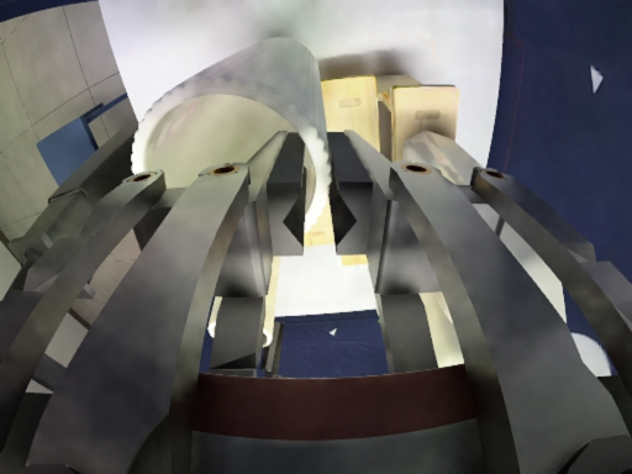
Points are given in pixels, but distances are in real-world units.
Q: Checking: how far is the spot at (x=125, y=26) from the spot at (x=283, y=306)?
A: ~750 mm
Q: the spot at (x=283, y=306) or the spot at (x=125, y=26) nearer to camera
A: It looks like the spot at (x=125, y=26) is nearer.
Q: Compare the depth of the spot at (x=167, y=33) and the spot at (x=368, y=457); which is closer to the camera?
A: The nearer one is the spot at (x=368, y=457).
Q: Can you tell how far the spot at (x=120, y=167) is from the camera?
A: The depth is 517 mm.
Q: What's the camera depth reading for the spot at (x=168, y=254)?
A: Its depth is about 26 mm.
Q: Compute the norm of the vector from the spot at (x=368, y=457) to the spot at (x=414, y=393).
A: Around 6 mm.
